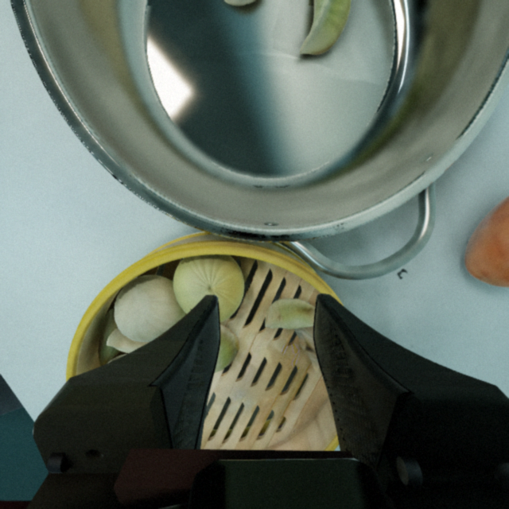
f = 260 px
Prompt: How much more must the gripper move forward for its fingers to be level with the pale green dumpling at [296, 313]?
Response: 8 centimetres

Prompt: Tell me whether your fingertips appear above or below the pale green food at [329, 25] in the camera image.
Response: Below

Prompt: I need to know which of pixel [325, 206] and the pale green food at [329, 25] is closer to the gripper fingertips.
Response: Pixel [325, 206]

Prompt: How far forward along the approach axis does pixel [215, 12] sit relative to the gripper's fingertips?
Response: 15 centimetres

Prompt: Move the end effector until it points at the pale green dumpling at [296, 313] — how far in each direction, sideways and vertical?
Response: 3 centimetres to the right, 5 centimetres down

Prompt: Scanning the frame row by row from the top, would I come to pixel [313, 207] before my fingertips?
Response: Yes

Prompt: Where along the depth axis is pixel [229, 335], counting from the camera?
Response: 22 centimetres

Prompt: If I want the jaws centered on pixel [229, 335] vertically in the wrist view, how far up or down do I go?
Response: 8 centimetres down

